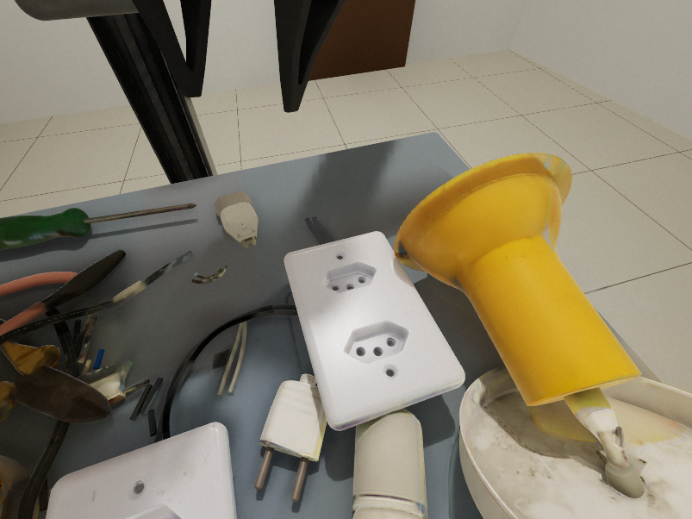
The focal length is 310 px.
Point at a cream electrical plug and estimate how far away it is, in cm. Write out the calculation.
Location: (240, 219)
Edge pixels: (223, 225), (254, 212)
Size in the image = √((254 − 223)² + (225 − 212)²) = 34 px
Physical size ≈ 3.0 cm
Depth = focal length × physical size ÷ size in the image = 310 × 3.0 ÷ 34 = 27.4 cm
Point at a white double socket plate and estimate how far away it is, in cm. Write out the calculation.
Location: (363, 303)
Edge pixels: (352, 237), (399, 409)
Size in the image = √((399 − 352)² + (409 − 237)²) = 178 px
Physical size ≈ 11.4 cm
Depth = focal length × physical size ÷ size in the image = 310 × 11.4 ÷ 178 = 19.9 cm
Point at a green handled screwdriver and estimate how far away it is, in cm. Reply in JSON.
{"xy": [21, 234], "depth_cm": 26.0}
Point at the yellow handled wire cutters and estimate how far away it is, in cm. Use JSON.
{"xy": [40, 372], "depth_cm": 18.7}
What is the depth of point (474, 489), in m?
0.129
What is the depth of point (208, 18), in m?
0.194
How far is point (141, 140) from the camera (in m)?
1.703
